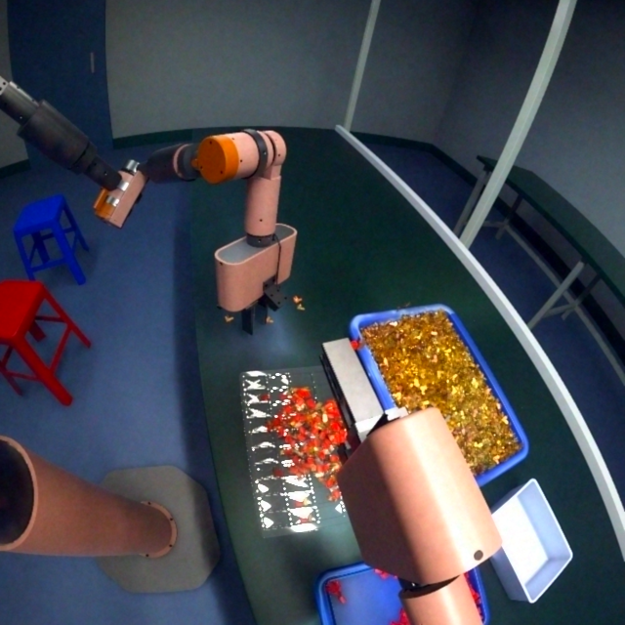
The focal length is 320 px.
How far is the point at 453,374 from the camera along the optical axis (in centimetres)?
54.6

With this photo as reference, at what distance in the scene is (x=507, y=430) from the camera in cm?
47.9

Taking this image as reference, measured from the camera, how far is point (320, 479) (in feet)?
1.390

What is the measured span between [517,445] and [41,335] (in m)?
1.901

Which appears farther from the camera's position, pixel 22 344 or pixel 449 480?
pixel 22 344

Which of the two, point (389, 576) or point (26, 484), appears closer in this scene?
point (26, 484)

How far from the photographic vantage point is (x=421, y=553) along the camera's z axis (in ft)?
0.349

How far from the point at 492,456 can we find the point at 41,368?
1.418 m

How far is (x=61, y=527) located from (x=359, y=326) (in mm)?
631

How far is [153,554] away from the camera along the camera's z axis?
76.2cm

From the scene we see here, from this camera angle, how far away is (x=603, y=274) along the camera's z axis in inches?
45.27

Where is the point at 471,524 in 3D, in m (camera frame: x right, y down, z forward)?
(0.071, 0.094, 0.106)

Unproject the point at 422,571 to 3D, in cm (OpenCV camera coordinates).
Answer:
(4.9, 11.6, 10.3)

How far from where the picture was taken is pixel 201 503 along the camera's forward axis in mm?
935

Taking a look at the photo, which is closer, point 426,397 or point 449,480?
point 449,480

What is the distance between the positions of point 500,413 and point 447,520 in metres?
0.501

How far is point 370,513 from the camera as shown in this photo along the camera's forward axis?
15.9cm
